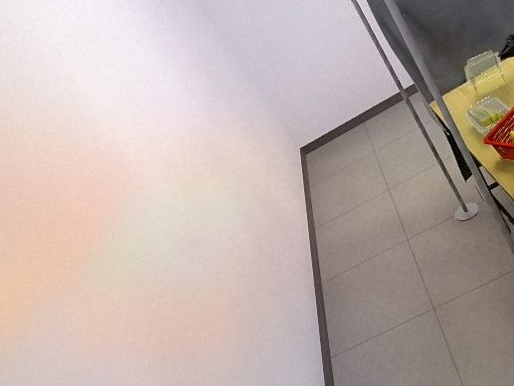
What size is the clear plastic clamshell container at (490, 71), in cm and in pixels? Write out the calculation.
Actual size ≈ 15.6 cm
Edge pixels: (466, 80), (501, 66)
Apparent size = √((501 − 466)² + (80 − 66)²) = 38 px
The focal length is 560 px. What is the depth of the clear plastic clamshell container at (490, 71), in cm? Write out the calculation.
Depth = focal length × actual size ÷ apparent size = 560 × 15.6 ÷ 38 = 229.9 cm
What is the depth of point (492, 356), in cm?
235.9
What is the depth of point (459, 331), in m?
2.550
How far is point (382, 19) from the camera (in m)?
2.498
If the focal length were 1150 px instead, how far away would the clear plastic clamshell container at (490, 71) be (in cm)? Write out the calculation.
Depth = focal length × actual size ÷ apparent size = 1150 × 15.6 ÷ 38 = 472.1 cm
